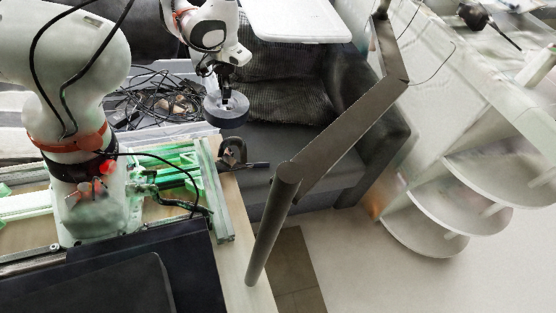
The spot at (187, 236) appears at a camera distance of 54 cm.
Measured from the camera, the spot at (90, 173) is 52 cm away.
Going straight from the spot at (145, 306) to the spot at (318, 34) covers 106 cm.
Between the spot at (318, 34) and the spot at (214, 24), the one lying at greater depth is the spot at (318, 34).
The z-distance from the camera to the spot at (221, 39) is 80 cm.
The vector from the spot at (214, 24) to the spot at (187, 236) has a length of 54 cm.
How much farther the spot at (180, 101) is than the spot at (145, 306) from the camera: 89 cm.
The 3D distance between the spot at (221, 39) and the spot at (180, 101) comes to 55 cm.
